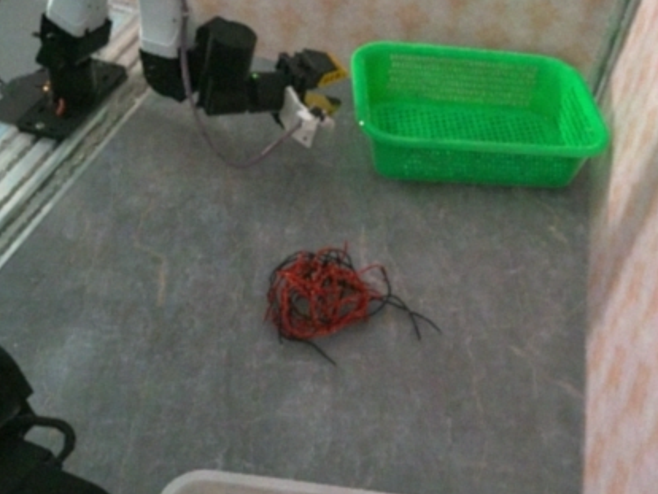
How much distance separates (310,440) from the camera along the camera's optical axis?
82.7cm

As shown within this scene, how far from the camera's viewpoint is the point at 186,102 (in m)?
1.24

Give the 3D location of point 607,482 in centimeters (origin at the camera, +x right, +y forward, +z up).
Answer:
(26.9, 73.1, -22.8)

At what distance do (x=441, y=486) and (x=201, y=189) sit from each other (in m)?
0.53

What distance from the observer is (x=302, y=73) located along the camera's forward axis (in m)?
1.06

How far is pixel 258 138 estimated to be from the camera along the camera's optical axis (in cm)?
118.8

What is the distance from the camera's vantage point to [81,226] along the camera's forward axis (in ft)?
3.38

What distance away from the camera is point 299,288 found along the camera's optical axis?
0.89 meters

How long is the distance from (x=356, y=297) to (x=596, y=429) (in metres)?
0.31

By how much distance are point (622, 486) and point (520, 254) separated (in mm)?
419

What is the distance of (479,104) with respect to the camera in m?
1.28

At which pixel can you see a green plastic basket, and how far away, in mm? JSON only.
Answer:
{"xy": [414, 121], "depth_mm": 1250}

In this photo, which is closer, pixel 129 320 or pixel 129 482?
pixel 129 482

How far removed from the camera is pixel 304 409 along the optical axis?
0.85 m

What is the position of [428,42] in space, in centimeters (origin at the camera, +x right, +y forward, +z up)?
(17.2, 133.4, 35.6)

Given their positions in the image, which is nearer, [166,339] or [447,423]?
[447,423]

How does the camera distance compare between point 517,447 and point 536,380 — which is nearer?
point 517,447

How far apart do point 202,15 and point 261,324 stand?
2.370ft
